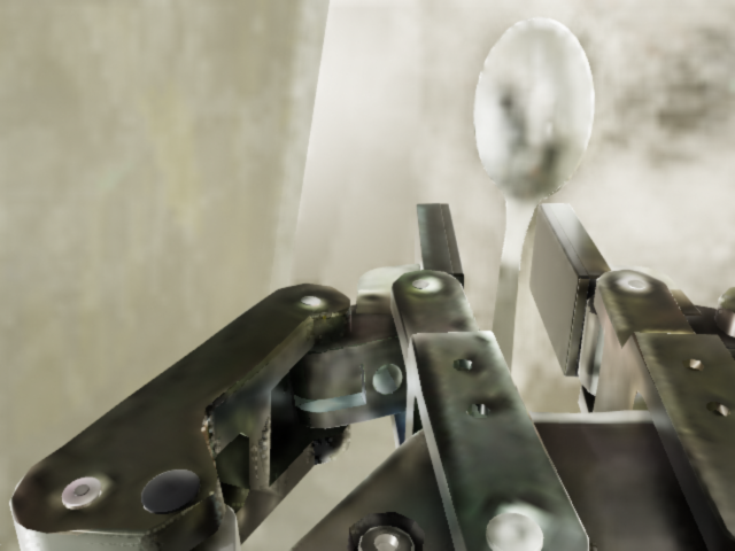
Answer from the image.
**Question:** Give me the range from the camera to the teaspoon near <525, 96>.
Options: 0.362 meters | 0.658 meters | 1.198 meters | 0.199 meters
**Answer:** 0.199 meters

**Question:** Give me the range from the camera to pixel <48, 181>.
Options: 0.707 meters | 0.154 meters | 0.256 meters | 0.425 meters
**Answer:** 0.154 meters

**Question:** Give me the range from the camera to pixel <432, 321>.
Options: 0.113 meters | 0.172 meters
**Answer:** 0.113 meters

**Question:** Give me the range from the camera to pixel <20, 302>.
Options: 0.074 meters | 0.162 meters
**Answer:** 0.162 meters

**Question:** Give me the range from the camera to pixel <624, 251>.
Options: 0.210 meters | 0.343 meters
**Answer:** 0.210 meters

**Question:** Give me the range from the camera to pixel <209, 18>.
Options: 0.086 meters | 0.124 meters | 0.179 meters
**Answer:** 0.179 meters

